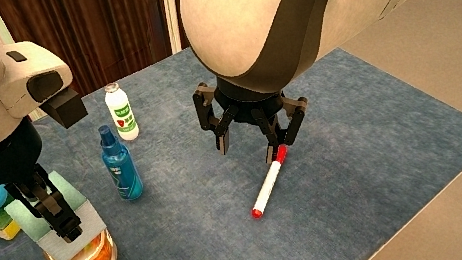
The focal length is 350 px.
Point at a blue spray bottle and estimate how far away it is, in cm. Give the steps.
Position in the image: (125, 178)
Edges: (109, 173), (133, 163)
Size in the image = sqrt((133 - 109)**2 + (173 - 163)**2) = 26 px
Physical size ~ 4.0 cm
Distance from the camera = focal length * physical size / size in the image = 350 * 4.0 / 26 = 53.8 cm
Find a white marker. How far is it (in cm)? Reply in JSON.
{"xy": [261, 204], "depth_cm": 54.6}
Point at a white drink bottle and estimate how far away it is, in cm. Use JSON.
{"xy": [117, 99], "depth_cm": 58.5}
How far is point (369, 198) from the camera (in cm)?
55.7
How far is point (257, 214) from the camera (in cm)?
53.9
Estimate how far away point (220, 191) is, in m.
0.586
